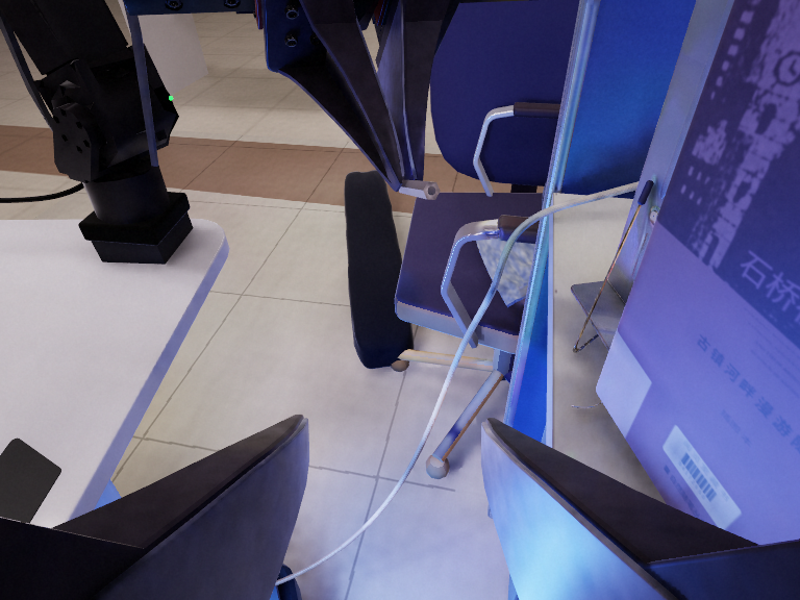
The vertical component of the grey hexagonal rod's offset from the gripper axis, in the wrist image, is 5.5 centimetres up.
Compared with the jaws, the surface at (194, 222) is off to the left.
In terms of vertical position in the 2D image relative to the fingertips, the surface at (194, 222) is further up.
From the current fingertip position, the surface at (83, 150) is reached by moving 23.2 centimetres to the left, 8.5 centimetres up and 27.1 centimetres forward.
